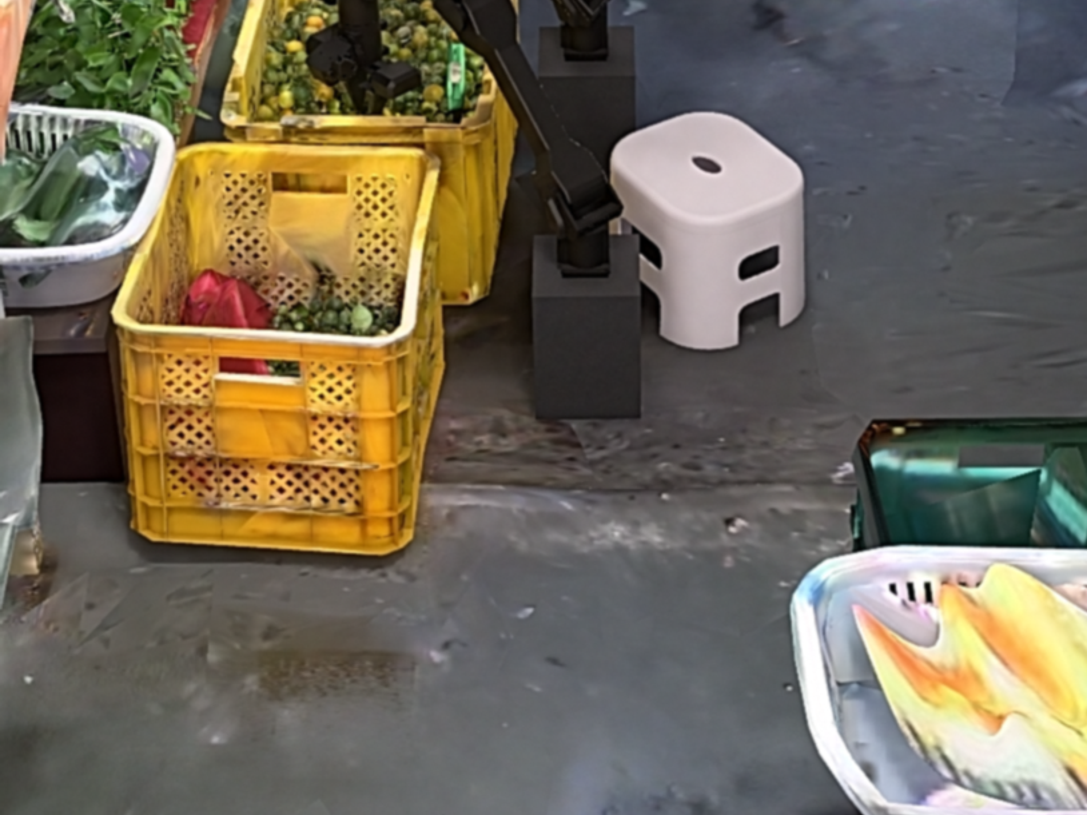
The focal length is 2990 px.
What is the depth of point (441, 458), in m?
3.895
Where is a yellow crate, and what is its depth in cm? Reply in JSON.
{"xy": [395, 413], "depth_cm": 357.8}
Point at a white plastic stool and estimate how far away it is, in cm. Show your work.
Pixel: (688, 194)
Edges: (705, 112), (708, 348)
Apparent size = √((708 - 705)² + (348 - 112)²) = 236 px
Real size ≈ 34.1 cm
Depth = focal length × real size / apparent size = 2990 × 34.1 / 236 = 432.0 cm
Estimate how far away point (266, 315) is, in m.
4.056
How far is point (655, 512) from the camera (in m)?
3.778
